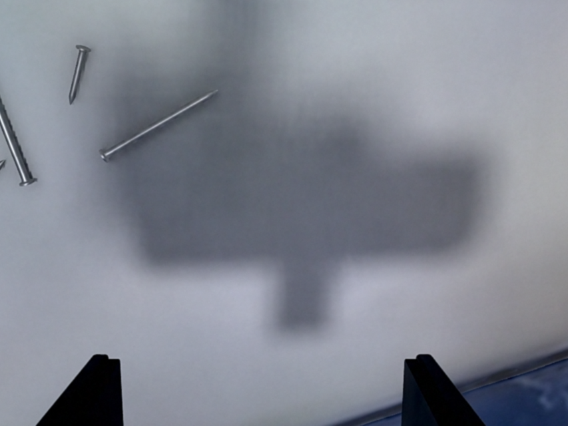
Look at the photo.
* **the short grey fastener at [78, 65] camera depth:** 0.243 m
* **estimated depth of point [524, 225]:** 0.299 m
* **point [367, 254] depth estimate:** 0.294 m
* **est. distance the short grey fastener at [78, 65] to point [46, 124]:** 0.030 m
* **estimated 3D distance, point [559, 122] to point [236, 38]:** 0.156 m
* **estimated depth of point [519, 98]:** 0.276 m
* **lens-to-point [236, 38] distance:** 0.251 m
